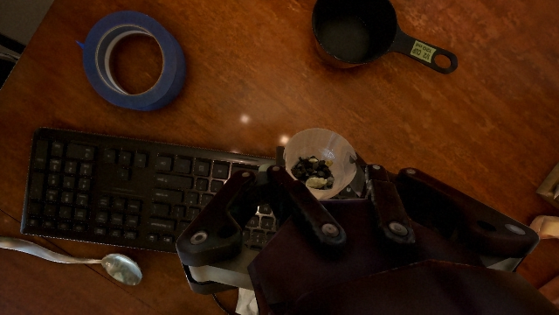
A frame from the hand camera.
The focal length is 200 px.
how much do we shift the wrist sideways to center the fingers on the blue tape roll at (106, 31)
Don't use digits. nine inches to the left
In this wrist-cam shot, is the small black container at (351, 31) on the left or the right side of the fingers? right
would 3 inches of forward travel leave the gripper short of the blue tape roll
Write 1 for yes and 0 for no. 1
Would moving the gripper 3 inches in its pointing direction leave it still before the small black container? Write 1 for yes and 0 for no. 1
